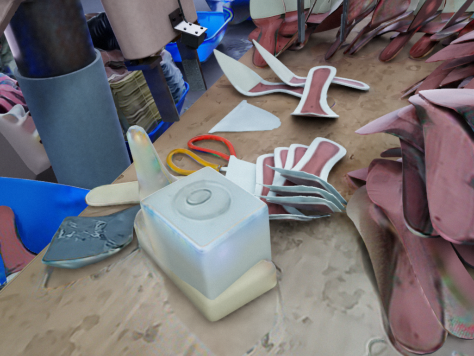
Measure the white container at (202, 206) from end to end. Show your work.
True size ≈ 15.9 cm
Opposite edges: (177, 180), (249, 301)
Size in the image = √((249 - 177)² + (301 - 180)²) = 141 px
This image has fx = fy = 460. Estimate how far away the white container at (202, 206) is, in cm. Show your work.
Depth = focal length · true size / size in the image = 460 · 15.9 / 141 = 51.9 cm
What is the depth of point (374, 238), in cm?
51.4
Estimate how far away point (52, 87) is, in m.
0.894
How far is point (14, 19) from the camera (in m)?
0.827
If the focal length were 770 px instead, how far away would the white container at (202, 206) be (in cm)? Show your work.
Depth = focal length · true size / size in the image = 770 · 15.9 / 141 = 86.8 cm
